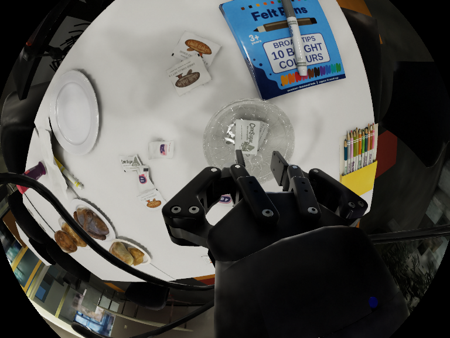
> The gripper must shift which way to line up with the small pepper flake sachet at x=154, y=198, left or right? Reply in plain English.
Left, I think.
> The gripper must shift which way to line up with the pepper packet at x=188, y=48, left or right? Reply in plain English.
Left, I think.
> The gripper must shift which way to line up with the yellow pencil pack at x=364, y=181, left or right? Reply in plain English.
Right, I think.
> The gripper must shift which way to line up with point x=102, y=75, left or right? Reply in plain English.
Left, I think.
> The gripper must shift which way to line up with point x=331, y=110, left or right? Reply in plain English.
Right, I think.
> The gripper must shift which way to line up with point x=302, y=117, left or right? Reply in plain English.
Right, I think.
> For pointing straight at the yellow pencil pack at x=364, y=181, is the needed shift up or down in the camera frame? Reply in plain English.
Go down to aim at the yellow pencil pack at x=364, y=181.
